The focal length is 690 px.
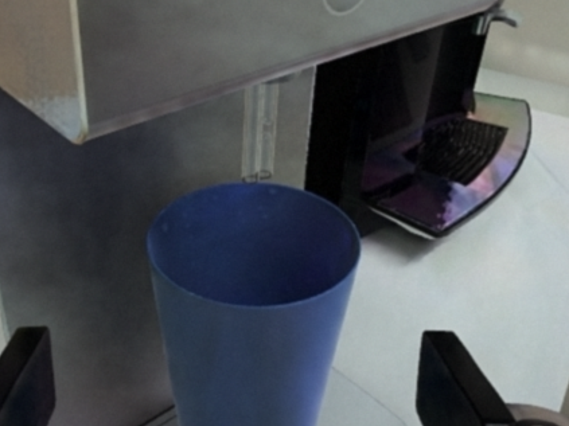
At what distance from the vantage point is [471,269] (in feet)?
1.826

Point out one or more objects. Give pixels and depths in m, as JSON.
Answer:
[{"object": "blue cup", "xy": [273, 254], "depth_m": 0.334}]

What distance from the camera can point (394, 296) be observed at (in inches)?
20.58

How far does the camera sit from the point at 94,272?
0.998 ft

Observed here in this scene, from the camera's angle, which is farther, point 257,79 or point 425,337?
point 257,79

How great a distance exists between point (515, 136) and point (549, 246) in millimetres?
120

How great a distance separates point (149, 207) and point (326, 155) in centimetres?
25.1

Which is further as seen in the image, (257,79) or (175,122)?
(175,122)

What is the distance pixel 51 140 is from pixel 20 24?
0.321ft

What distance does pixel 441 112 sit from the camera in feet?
2.266

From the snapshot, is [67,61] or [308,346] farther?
[308,346]

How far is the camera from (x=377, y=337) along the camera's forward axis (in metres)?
0.485

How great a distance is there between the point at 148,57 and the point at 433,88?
536 millimetres

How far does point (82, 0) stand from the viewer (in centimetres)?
14.4

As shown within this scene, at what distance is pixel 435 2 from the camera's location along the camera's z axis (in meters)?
0.237

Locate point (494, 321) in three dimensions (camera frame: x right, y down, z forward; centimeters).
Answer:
(14.8, 7.7, 50.8)

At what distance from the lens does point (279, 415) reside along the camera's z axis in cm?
28.9

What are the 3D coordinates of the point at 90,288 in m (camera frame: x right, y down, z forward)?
(-0.088, 0.034, 0.307)
